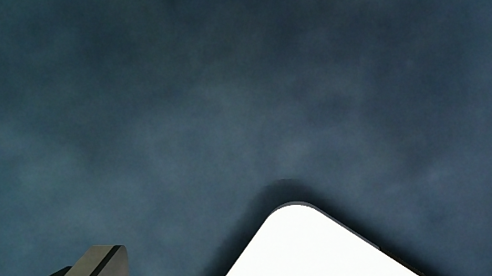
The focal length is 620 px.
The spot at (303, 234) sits 3.0 centimeters from the gripper's fingertips.
